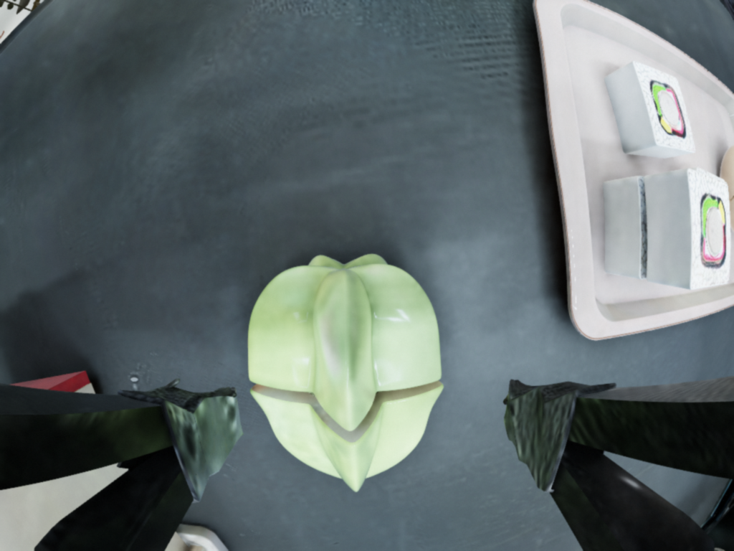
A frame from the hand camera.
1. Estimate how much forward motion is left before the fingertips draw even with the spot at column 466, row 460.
0.03 m
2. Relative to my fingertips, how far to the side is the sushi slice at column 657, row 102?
0.12 m right
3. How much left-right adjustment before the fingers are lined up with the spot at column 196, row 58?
0.07 m left
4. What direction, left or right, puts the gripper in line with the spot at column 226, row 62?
Left
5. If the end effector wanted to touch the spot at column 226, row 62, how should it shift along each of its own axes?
0.05 m left / 0.11 m up / 0.03 m forward
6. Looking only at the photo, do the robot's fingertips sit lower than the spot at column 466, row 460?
No
